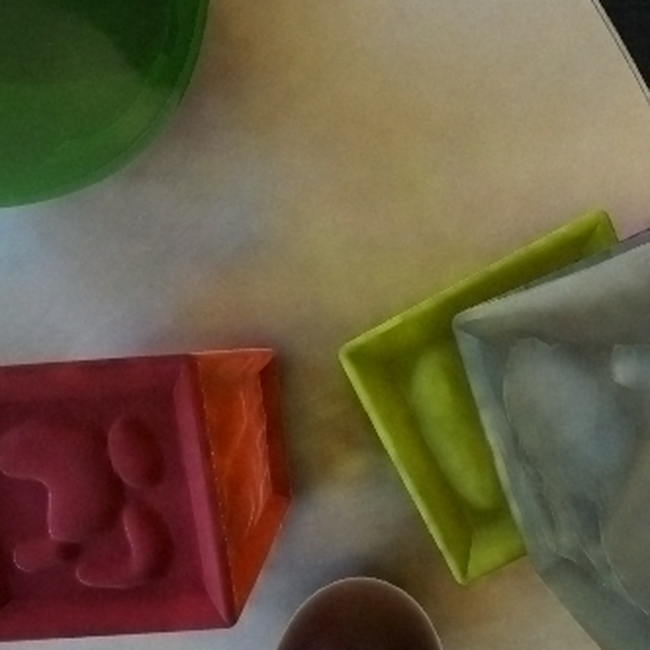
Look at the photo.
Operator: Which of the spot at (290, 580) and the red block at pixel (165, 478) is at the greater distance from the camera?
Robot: spot at (290, 580)
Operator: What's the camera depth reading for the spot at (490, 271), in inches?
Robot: 2.4
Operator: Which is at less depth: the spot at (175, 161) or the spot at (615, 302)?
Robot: spot at (615, 302)
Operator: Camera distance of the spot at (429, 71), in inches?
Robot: 4.8
